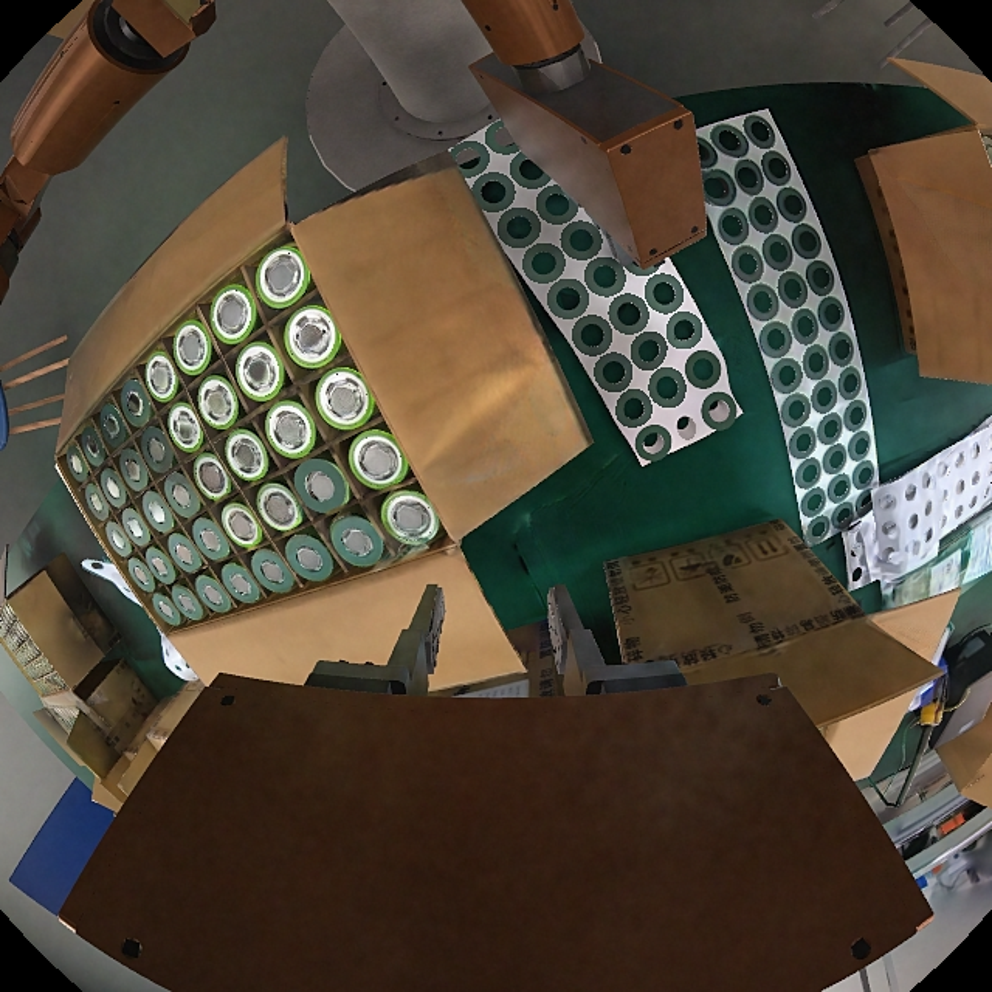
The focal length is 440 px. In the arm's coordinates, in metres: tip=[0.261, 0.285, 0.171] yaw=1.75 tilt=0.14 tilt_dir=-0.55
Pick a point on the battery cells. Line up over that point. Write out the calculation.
Battery cells: pixel (151, 445)
Going straight down, the gripper lands at: (519, 447)
Error right in the picture ≈ -0.235 m
Error up in the picture ≈ 0.051 m
Picture right, in the arm's axes = (cos(yaw), sin(yaw)) = (cos(1.75), sin(1.75)) = (-0.178, 0.984)
Picture up, in the arm's axes = (-sin(yaw), cos(yaw)) = (-0.984, -0.178)
Move = error right * picture right + error up * picture up = -0.235 * (-0.178, 0.984) + 0.051 * (-0.984, -0.178) = (-0.008, -0.240) m
New position = tip + move = (0.261, 0.285) + (-0.008, -0.240) = (0.253, 0.045) m
Distance to move = sqrt((-0.008)^2 + (-0.240)^2) = 0.240 m
Lined up already (within 0.02 m)? 0.240 >= 0.02, so no
